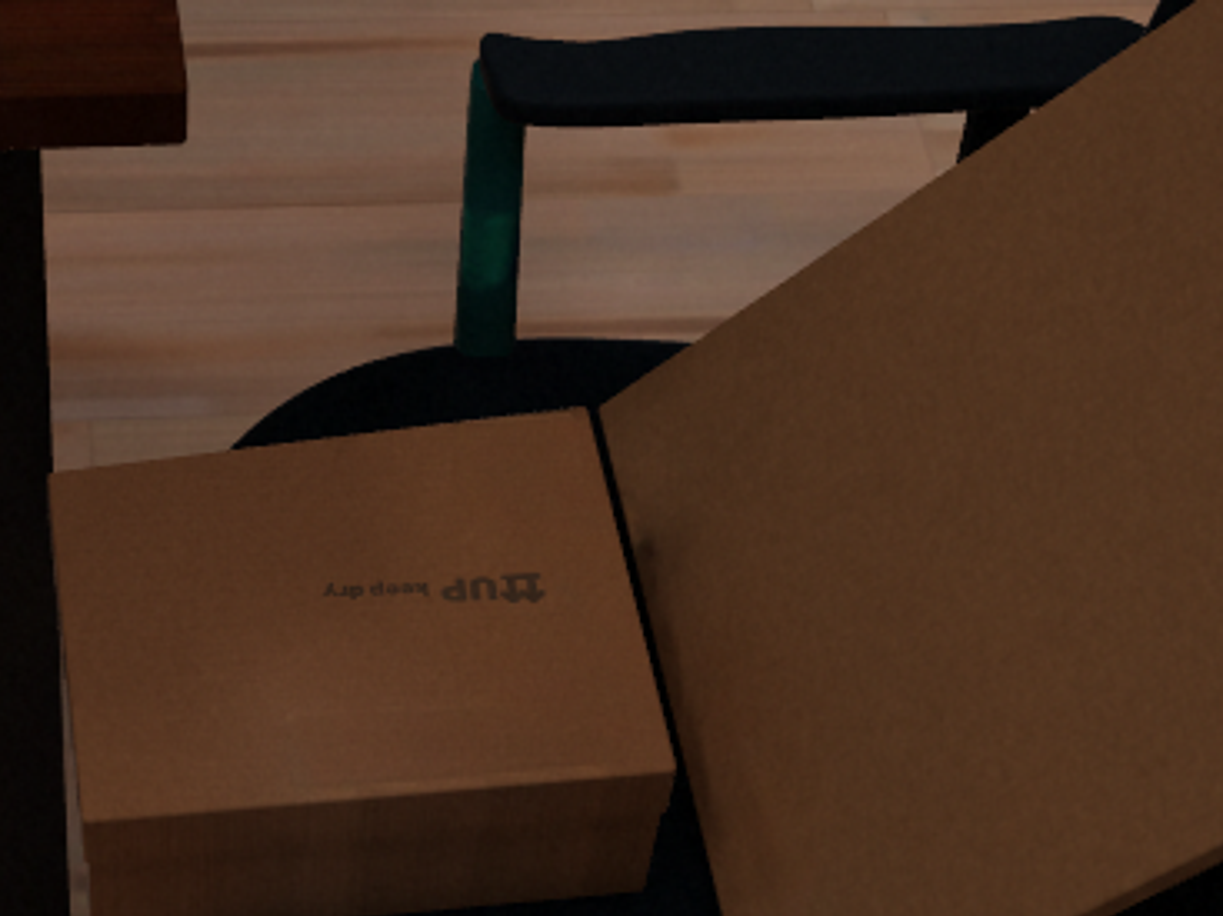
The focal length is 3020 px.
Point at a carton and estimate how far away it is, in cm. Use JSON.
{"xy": [301, 617], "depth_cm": 117.3}
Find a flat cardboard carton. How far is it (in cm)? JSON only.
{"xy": [1191, 531], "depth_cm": 109.9}
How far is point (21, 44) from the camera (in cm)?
106.4
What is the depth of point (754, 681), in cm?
122.9
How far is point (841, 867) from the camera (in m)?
1.163
